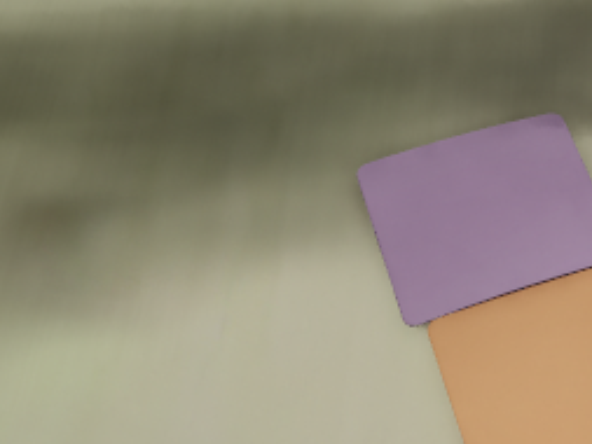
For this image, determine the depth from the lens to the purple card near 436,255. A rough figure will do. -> 79 cm
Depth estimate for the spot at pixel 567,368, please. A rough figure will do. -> 73 cm
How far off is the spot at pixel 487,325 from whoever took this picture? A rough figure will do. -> 75 cm
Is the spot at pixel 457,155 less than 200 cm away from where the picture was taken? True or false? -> True
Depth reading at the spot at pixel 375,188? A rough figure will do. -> 82 cm
